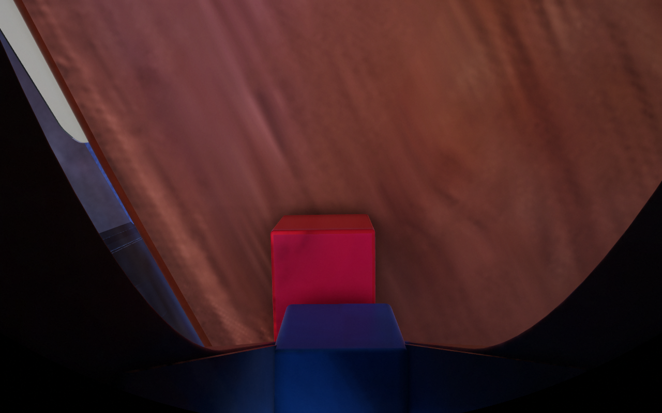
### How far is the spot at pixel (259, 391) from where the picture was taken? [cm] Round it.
8 cm

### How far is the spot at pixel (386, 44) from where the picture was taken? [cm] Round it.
16 cm

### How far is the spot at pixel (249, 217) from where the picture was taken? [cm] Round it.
16 cm

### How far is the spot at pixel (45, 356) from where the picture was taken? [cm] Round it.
3 cm

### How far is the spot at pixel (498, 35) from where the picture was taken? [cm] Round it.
15 cm

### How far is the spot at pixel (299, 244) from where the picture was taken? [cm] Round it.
13 cm

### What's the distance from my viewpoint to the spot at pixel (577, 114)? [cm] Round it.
16 cm

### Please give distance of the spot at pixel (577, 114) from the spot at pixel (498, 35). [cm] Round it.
4 cm

